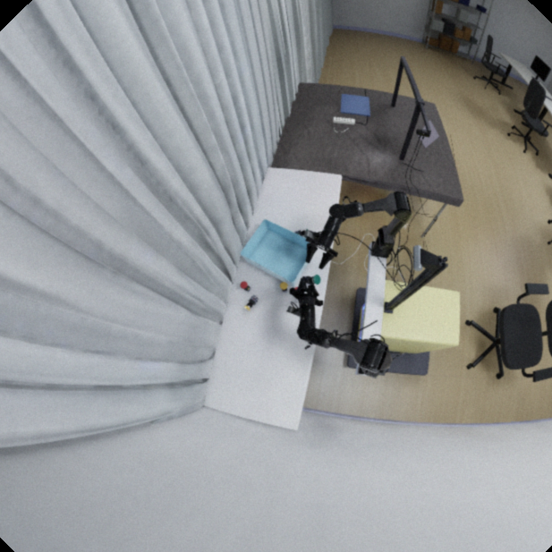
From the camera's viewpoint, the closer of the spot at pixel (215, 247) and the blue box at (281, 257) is the spot at pixel (215, 247).
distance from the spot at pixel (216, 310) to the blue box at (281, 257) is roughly 0.46 m
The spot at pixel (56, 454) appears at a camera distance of 0.30 m.
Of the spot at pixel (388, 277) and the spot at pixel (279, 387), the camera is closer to the spot at pixel (279, 387).
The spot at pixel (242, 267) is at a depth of 1.38 m.
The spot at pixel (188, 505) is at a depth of 0.34 m.
